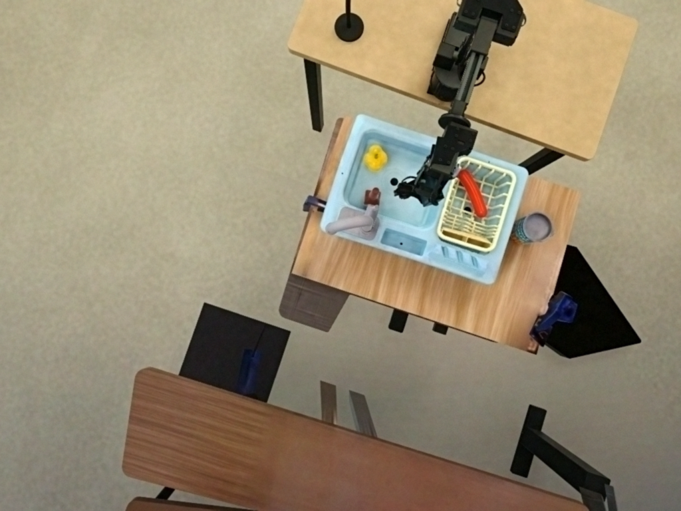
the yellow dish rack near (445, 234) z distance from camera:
99 centimeters.
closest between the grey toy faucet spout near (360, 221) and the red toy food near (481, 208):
The grey toy faucet spout.
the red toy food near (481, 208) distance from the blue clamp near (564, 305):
27 centimeters.
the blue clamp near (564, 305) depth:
97 centimeters.
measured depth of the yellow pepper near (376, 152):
97 centimeters.
